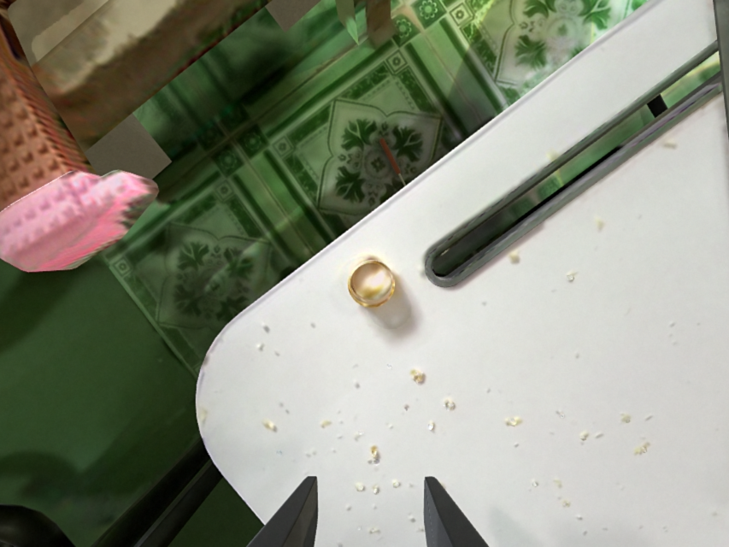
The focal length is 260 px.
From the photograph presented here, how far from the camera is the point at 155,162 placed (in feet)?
1.305

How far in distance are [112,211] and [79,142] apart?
9.1cm

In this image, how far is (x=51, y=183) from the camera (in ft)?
0.340

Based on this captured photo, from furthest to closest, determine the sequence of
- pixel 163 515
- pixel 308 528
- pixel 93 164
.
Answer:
pixel 93 164 > pixel 163 515 > pixel 308 528

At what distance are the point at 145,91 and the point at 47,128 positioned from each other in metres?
0.060

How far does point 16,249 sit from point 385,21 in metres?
0.465

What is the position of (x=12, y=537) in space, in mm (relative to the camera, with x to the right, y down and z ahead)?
(-263, 199, 212)

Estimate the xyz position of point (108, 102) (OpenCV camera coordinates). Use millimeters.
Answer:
(-131, -89, 144)

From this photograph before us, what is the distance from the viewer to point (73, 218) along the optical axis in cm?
10.4

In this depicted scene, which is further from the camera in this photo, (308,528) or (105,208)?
(105,208)

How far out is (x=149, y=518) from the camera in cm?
22.4

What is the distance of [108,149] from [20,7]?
0.932ft

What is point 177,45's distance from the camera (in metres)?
0.139

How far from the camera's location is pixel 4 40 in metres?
0.110

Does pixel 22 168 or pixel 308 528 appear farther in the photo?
pixel 22 168

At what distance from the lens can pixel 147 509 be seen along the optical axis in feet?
0.743

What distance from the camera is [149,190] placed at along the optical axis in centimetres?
11.2
